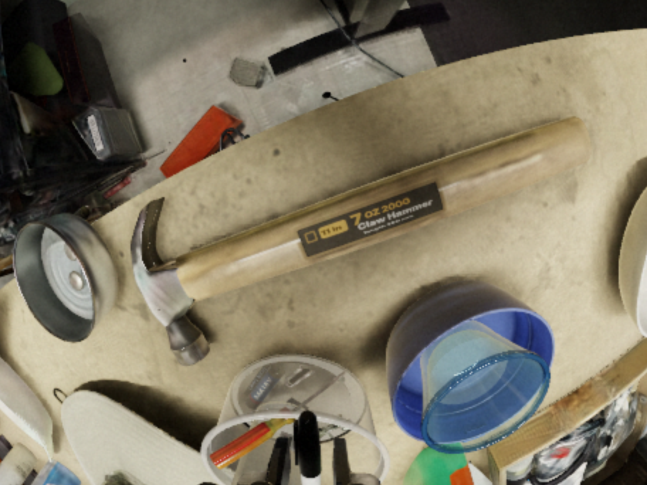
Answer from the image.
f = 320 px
Determine the displacement, expressed in the gripper frame, that brings the fingertips to pixel (219, 199). Use a full sentence.
I can touch pixel (219, 199) with my fingertips by moving 53 mm to the left, 133 mm up and 32 mm forward.

The grey round tin at pixel (100, 291): left or right of the hand? Use a full sentence.
The side of the gripper that the grey round tin at pixel (100, 291) is on is the left.

The light blue container at pixel (474, 396) — how much sideways and how much up or down to line up? Use a full sentence.
Lining up the fingers on the light blue container at pixel (474, 396) means moving them 110 mm to the right and 2 mm up.

Need the left-right offset of the hammer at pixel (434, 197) wrt the fingertips. Use a full sentence.
The lateral offset of the hammer from the gripper fingertips is 61 mm to the right.

Give the horizontal offset in the image from the fingertips to pixel (424, 95). Use a full sentence.
Centering the tool tip on pixel (424, 95) calls for a sideways translation of 62 mm to the right.

Along the direction of approach, how far does the hammer lie ahead of the tips? Use a full sentence.
Moving straight along its axis, the tool tip reaches the level of the hammer after 7 mm.

What's the camera's distance to the light blue container at pixel (474, 396)? Use a full sentence.
In this image, the depth of the light blue container at pixel (474, 396) is roughly 178 mm.

